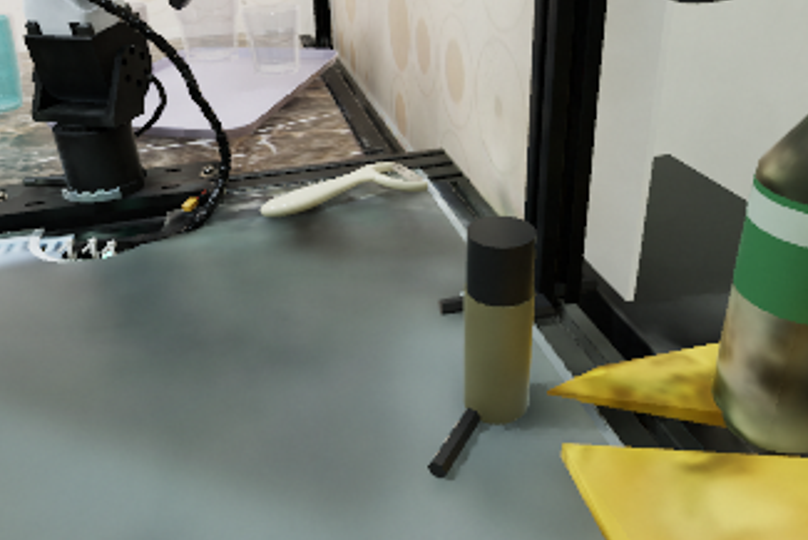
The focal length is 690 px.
The real-world width of the clear glass at <282, 48> is close to seventy-three millimetres.
In the real world, the longest dimension of the cylindrical container at <503, 304> is about one hundred seven millimetres.
The photo places the cylindrical container at <503, 304> at a depth of three hundred sixteen millimetres.
The distance of the clear glass at <282, 48> from the cylindrical container at <503, 304> is about seven hundred forty-four millimetres.
Edge to edge, the cylindrical container at <503, 304> spans thirty-one millimetres.
